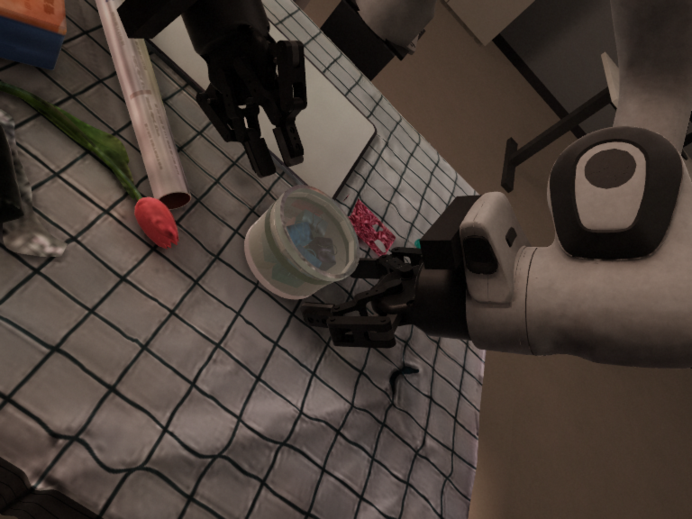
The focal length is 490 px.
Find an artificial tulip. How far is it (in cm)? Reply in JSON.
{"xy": [150, 211], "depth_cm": 41.0}
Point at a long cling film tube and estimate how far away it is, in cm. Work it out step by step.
Pixel: (143, 110)
Edge pixels: (127, 107), (161, 96)
Apparent size = √((161 - 127)² + (107 - 96)²) = 36 px
Real size ≈ 3.3 cm
Distance = focal length · real size / apparent size = 490 · 3.3 / 36 = 44.9 cm
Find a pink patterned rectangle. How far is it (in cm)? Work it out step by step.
Pixel: (362, 221)
Edge pixels: (352, 211), (389, 248)
Apparent size = √((389 - 352)² + (248 - 211)²) = 52 px
Real size ≈ 6.8 cm
Distance = focal length · real size / apparent size = 490 · 6.8 / 52 = 64.1 cm
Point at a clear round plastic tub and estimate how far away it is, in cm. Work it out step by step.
Pixel: (261, 243)
Edge pixels: (255, 221), (305, 297)
Apparent size = √((305 - 255)² + (297 - 221)²) = 91 px
Real size ≈ 9.0 cm
Distance = focal length · real size / apparent size = 490 · 9.0 / 91 = 48.5 cm
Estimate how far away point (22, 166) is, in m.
0.386
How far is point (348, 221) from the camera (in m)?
0.513
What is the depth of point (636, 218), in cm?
32.7
